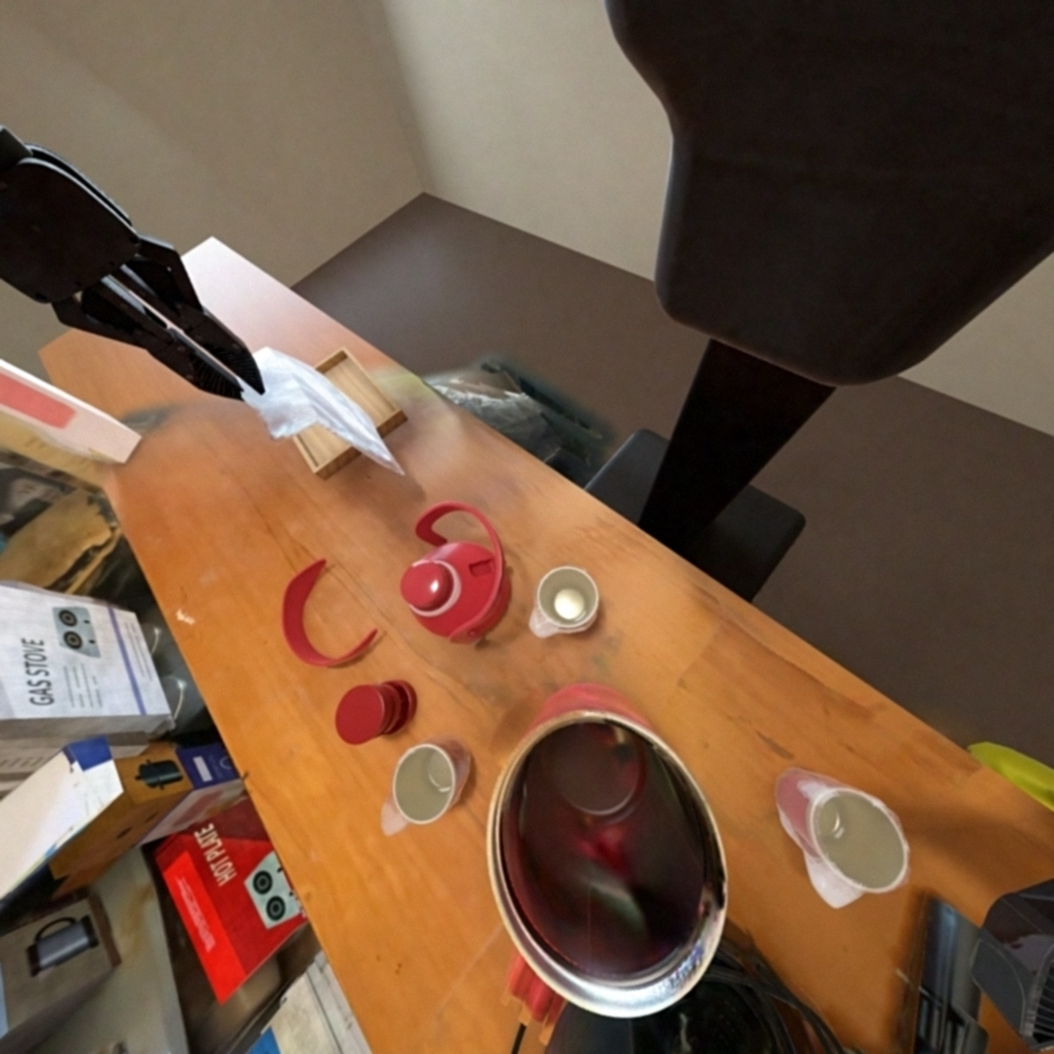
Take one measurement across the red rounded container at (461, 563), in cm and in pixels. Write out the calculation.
True span ≈ 15.1 cm
Edges: (455, 643), (466, 504)
Apparent span = √((466 − 455)² + (643 − 504)²) = 139 px
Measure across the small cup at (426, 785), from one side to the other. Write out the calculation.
True span ≈ 7.1 cm
Edges: (392, 774), (459, 797)
Apparent span = √((459 − 392)² + (797 − 774)²) = 71 px
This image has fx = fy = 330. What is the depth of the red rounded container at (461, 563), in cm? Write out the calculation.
Depth = focal length × true span / apparent span = 330 × 15.1 / 139 = 35.8 cm
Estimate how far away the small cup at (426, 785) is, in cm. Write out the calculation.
Depth = focal length × true span / apparent span = 330 × 7.1 / 71 = 33.0 cm
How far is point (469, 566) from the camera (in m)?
0.412
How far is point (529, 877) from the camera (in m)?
0.213
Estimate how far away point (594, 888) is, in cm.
23.7
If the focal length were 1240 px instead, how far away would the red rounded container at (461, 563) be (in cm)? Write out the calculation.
Depth = focal length × true span / apparent span = 1240 × 15.1 / 139 = 134.7 cm
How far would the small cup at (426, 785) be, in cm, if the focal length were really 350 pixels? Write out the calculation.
Depth = focal length × true span / apparent span = 350 × 7.1 / 71 = 35.0 cm
